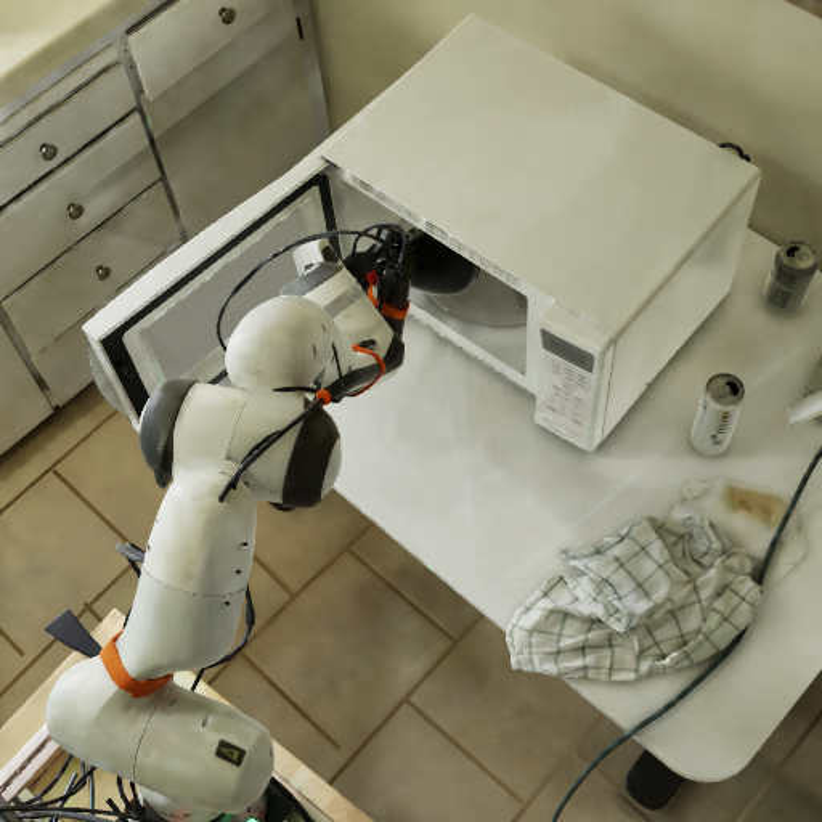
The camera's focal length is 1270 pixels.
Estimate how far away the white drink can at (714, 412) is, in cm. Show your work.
Actual span ≈ 5.8 cm
Edges: (698, 407), (736, 420)
Span in the image = √((736 − 698)² + (420 − 407)²) = 40 px
Depth = focal length × actual span / span in the image = 1270 × 5.8 / 40 = 184.2 cm
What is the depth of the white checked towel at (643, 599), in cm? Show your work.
Actual span ≈ 36.8 cm
Edges: (509, 650), (752, 559)
Span in the image = √((752 − 509)² + (650 − 559)²) = 259 px
Depth = focal length × actual span / span in the image = 1270 × 36.8 / 259 = 180.4 cm
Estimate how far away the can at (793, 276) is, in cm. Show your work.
Actual span ≈ 6.6 cm
Edges: (770, 269), (812, 283)
Span in the image = √((812 − 770)² + (283 − 269)²) = 44 px
Depth = focal length × actual span / span in the image = 1270 × 6.6 / 44 = 190.5 cm
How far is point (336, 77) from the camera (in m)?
2.742
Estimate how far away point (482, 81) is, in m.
1.895
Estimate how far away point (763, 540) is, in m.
1.841
